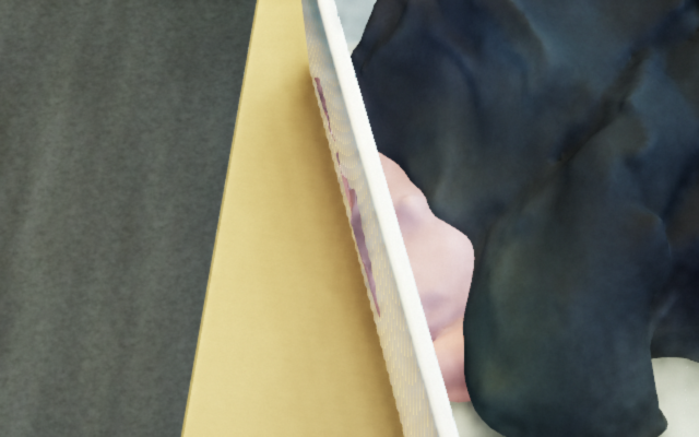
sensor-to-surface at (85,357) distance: 69.6 inches
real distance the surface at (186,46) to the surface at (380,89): 41.7 inches
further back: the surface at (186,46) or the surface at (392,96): The surface at (186,46)
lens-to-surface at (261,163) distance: 38.1 inches
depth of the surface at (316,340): 35.9 inches
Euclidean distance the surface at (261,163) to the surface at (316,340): 3.9 inches
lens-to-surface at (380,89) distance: 36.4 inches
